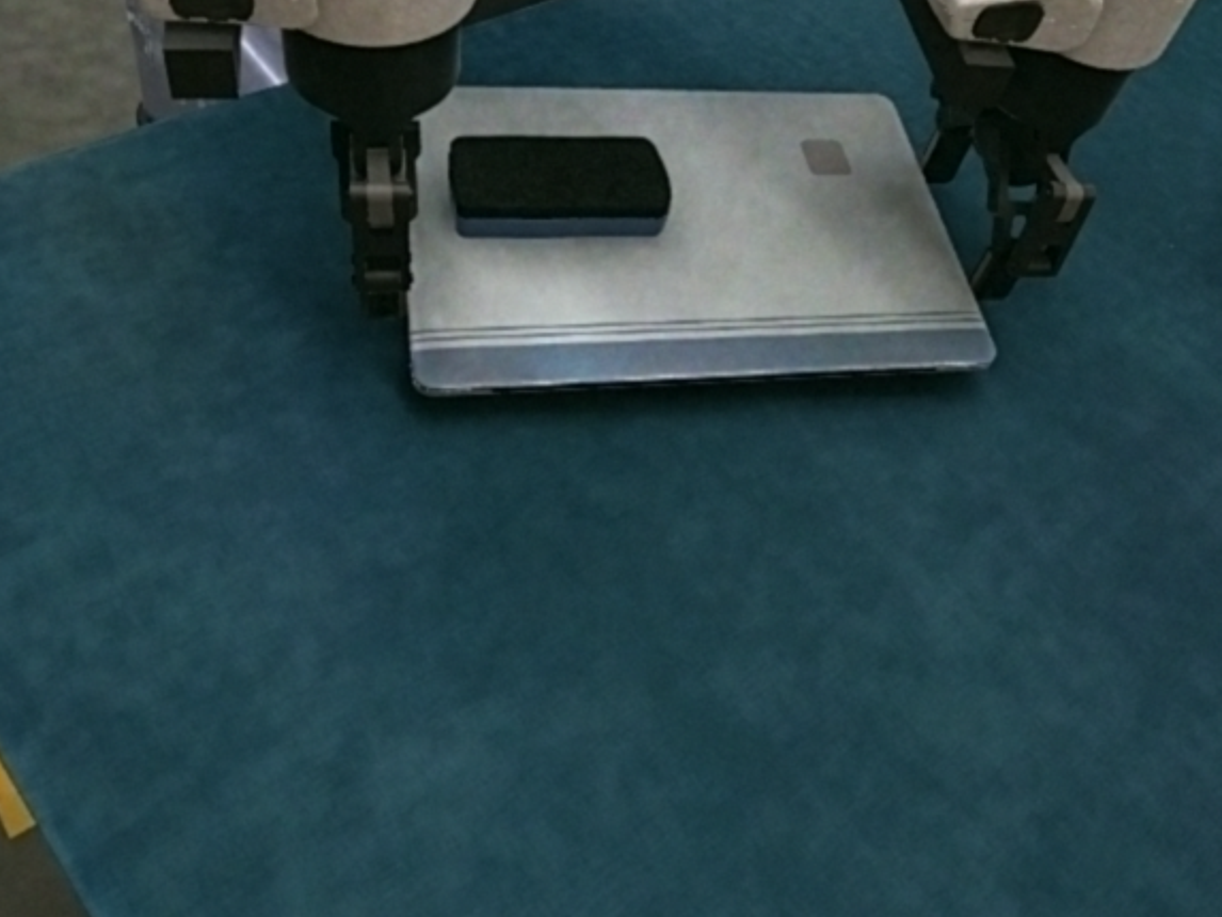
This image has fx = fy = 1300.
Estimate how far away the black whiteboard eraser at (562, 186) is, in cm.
66.7
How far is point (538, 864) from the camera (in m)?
0.50
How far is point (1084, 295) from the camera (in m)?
0.78
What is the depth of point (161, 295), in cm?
63.5
